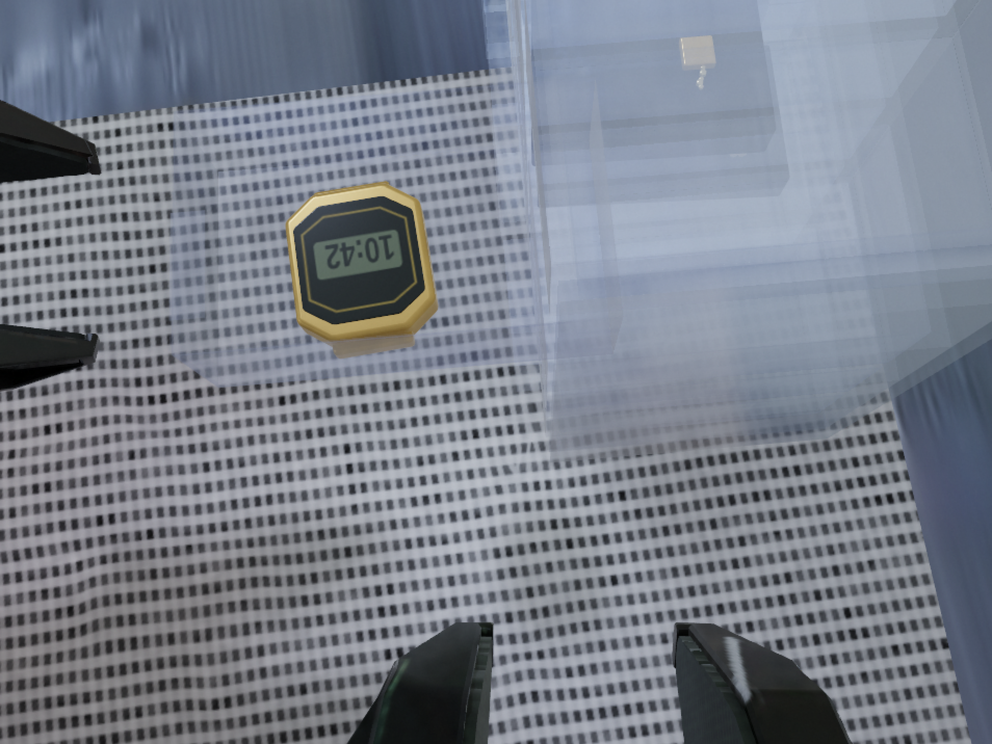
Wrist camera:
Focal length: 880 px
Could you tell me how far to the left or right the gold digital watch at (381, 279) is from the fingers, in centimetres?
Something like 4.2 centimetres left.

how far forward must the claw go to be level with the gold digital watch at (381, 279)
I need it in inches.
4.0 inches from the fingertips.

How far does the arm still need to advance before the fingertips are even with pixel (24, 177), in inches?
4.2 inches forward.

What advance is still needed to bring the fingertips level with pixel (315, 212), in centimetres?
That'd be 11.1 centimetres.

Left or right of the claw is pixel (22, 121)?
Left, no doubt.

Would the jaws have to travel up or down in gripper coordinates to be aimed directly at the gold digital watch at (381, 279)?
Move up.

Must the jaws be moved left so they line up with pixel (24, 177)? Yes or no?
Yes

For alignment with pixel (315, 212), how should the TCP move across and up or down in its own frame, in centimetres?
Move 5.7 centimetres left and 3.6 centimetres up.

